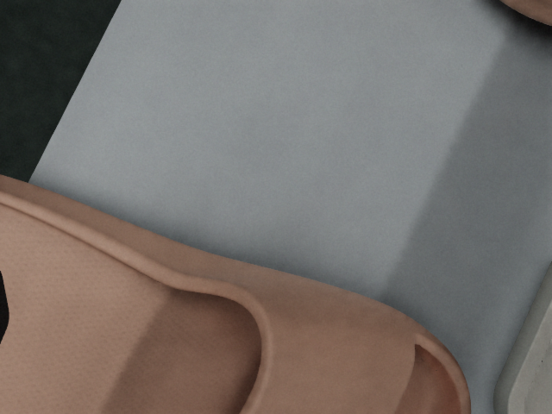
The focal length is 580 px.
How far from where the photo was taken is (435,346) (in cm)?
24.8

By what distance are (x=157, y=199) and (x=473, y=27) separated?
0.583ft

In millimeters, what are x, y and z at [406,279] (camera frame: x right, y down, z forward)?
(63, 35, 283)

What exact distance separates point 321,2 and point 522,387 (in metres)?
0.209

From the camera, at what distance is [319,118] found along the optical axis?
10.57 inches

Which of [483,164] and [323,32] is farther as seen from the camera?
[483,164]

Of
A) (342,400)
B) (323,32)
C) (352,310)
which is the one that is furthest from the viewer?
(323,32)

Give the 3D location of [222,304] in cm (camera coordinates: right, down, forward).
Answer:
(-2.1, 3.8, 23.1)

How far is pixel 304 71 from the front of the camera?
266 millimetres

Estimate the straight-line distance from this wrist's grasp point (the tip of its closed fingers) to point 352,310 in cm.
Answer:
13.6

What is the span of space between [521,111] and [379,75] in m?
0.082

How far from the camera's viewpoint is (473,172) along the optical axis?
29.3 cm

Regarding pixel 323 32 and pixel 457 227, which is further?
pixel 457 227

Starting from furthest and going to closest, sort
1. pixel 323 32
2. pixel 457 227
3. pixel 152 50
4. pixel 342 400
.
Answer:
1. pixel 457 227
2. pixel 323 32
3. pixel 152 50
4. pixel 342 400

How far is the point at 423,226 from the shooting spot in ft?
0.935

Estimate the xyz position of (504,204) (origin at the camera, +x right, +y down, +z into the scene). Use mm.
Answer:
(116, -1, 298)

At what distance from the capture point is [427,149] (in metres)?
0.285

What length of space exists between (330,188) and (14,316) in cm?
14.2

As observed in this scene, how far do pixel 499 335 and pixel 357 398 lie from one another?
0.130 m

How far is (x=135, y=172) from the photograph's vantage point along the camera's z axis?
245 millimetres

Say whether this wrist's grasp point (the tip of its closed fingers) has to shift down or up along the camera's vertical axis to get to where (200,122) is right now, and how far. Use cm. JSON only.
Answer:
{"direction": "up", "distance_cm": 5.1}

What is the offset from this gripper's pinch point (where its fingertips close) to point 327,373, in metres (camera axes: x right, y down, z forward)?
(0.016, 0.040, 0.100)

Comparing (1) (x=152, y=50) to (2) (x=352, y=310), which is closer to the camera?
(2) (x=352, y=310)

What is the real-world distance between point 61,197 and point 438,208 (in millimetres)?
174

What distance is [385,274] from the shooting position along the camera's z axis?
0.280 meters

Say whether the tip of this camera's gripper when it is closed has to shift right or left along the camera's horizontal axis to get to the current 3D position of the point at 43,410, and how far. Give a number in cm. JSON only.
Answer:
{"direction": "left", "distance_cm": 8.5}

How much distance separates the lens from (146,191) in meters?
0.246
